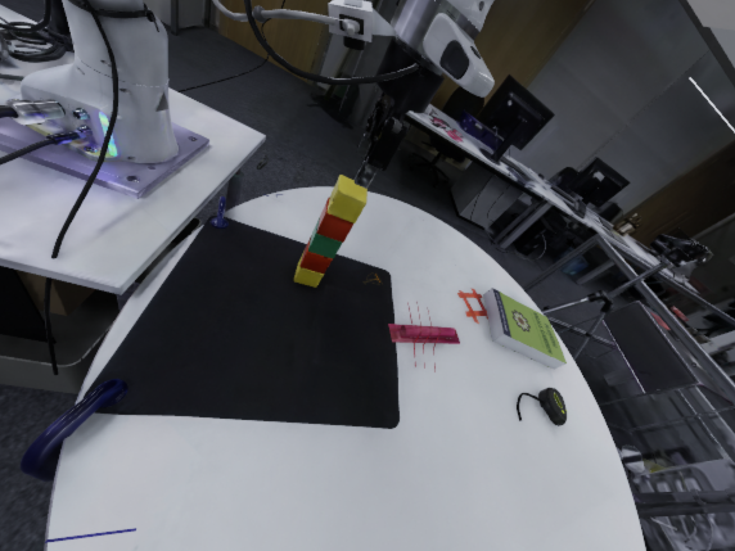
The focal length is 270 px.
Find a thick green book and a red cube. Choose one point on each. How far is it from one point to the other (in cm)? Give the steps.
Thick green book: pixel (537, 337), depth ≈ 82.3 cm
Red cube: pixel (339, 233), depth ≈ 46.4 cm
Difference in the image plane ≈ 61.0 cm
Depth difference = 82.3 − 46.4 = 35.9 cm
Total distance = √(difference in the image plane² + depth difference²) = √(61.0² + 35.9²) = 70.8 cm
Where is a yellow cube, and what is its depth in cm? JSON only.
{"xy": [346, 194], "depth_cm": 40.9}
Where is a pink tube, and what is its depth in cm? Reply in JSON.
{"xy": [409, 334], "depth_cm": 59.7}
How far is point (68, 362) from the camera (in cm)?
70.8
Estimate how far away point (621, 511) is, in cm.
61.0
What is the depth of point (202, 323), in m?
0.422
